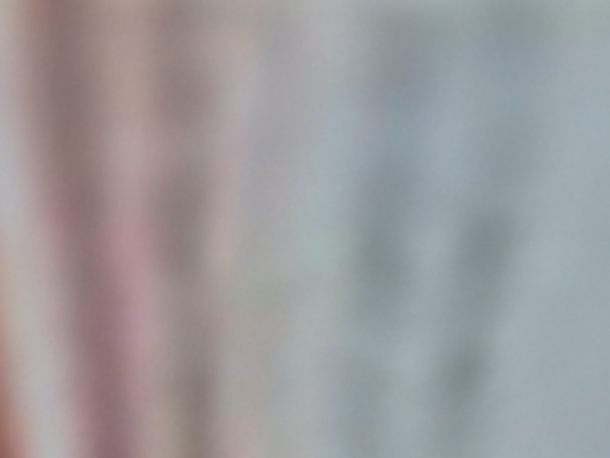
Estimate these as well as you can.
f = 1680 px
Could you estimate how far pixel [292, 326] is from the camera?
=> I'd estimate 1.8 inches.
Is pixel [577, 24] out past 2 inches from the camera?
=> no
please estimate depth for pixel [450, 282]
=> Roughly 1.8 inches from the viewpoint.
What's the camera depth reading for pixel [264, 361]?
=> Maybe 1.9 inches.
What is the distance between the camera and pixel [482, 425]?
=> The camera is 2.0 inches from pixel [482, 425].
camera to pixel [599, 340] distance pls
=> Estimated at 1.9 inches.
Pixel [203, 262] is how far from the camera?
=> The depth is 1.8 inches.
